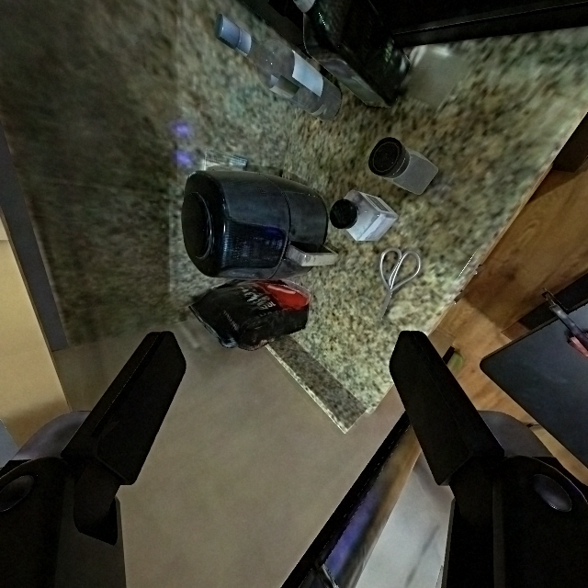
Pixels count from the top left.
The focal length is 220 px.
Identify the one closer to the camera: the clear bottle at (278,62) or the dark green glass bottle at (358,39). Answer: dark green glass bottle
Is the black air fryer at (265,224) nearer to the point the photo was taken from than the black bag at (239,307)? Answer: Yes
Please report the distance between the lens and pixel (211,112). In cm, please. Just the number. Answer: 53
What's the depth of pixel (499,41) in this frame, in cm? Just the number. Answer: 35
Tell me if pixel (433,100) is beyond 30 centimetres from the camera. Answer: Yes
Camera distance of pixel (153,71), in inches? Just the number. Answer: 17
